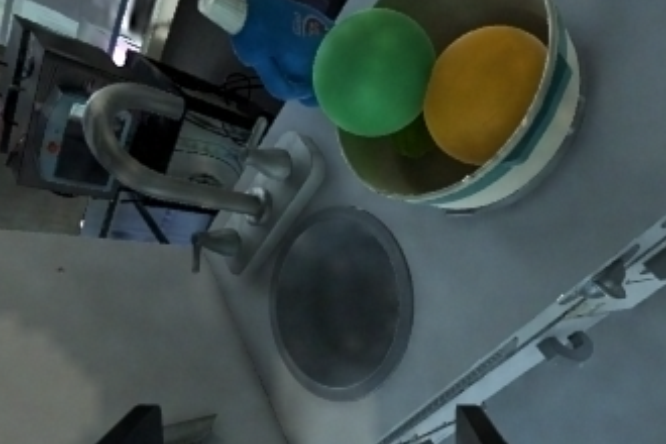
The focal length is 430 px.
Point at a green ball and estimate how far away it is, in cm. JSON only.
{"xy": [368, 49], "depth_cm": 19.8}
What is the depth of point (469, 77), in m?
0.19
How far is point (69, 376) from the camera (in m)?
0.32
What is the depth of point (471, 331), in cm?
28.6
